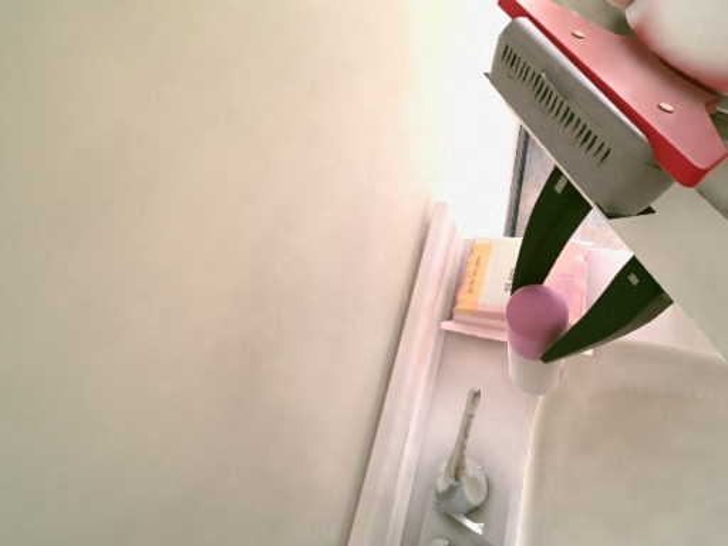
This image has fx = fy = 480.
Range to pixel (667, 282) in cm? Use a full sentence.
Pixel (667, 282) lies at roughly 19.4 cm from the camera.
Find the distance between pixel (667, 282) and the faucet handle at pixel (451, 477). I need it in cm. Use a full sentence.
Pixel (667, 282) and the faucet handle at pixel (451, 477) sit about 21.7 cm from each other.
Check: the faucet handle at pixel (451, 477) nearer than 70 cm to camera? (yes/no)
Yes
What depth does the camera see pixel (245, 535) at in cm? Use a full sentence.
Seen from the camera, pixel (245, 535) lies at a depth of 22.5 cm.
In terms of depth, which comes first from the camera: pixel (276, 371) or pixel (624, 117)? Use a full sentence.
Between pixel (624, 117) and pixel (276, 371), the nearer to the camera turns out to be pixel (624, 117).
